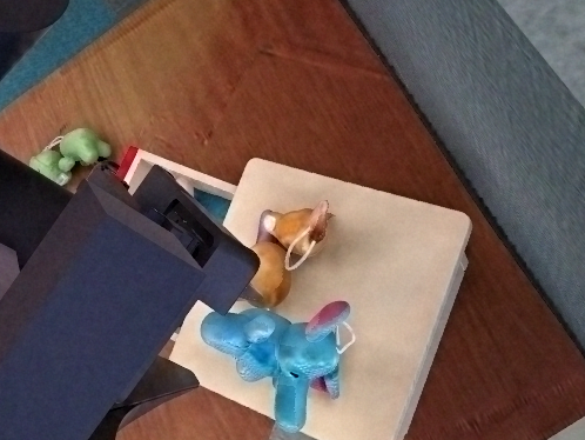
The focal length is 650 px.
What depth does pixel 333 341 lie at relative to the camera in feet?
1.114

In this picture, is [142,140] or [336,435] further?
[142,140]

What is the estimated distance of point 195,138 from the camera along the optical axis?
579 millimetres

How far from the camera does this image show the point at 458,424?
17.47 inches

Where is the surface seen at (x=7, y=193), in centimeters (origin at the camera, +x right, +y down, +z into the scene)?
(-8.3, -0.8, 18.7)

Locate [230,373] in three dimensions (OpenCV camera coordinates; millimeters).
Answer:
(-38, 95, 399)

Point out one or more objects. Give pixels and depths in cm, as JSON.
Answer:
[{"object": "blue plush toy", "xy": [255, 344], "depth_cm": 33.8}, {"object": "green plush toy", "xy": [80, 138], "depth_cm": 58.8}]

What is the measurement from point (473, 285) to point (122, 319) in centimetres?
37.5

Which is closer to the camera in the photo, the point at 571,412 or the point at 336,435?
the point at 336,435

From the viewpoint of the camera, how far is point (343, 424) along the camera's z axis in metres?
0.368

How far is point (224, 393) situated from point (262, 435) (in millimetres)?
106

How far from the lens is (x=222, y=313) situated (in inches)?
7.66

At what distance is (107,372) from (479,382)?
365 mm

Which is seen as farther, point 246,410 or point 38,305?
point 246,410

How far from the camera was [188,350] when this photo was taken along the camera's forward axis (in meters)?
0.413

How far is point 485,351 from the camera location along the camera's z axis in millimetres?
451

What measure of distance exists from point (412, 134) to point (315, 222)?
0.174m

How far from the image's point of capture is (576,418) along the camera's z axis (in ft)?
1.387
